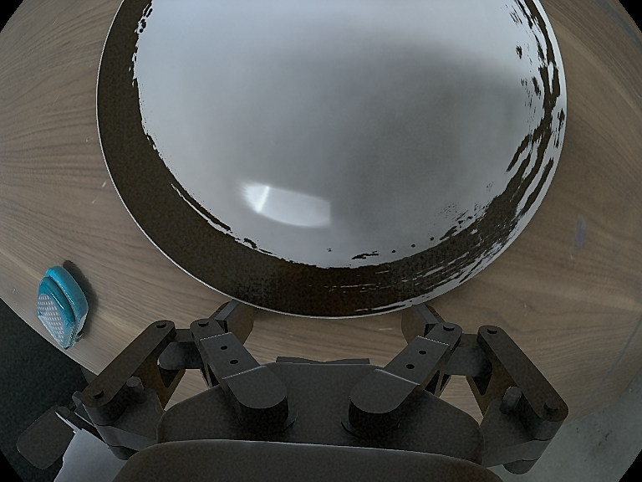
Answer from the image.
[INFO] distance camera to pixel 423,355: 7.0 cm
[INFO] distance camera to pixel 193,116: 11.2 cm
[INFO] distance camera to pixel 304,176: 12.1 cm
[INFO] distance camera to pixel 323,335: 15.3 cm
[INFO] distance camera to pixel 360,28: 9.5 cm
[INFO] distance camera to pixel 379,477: 1.8 cm
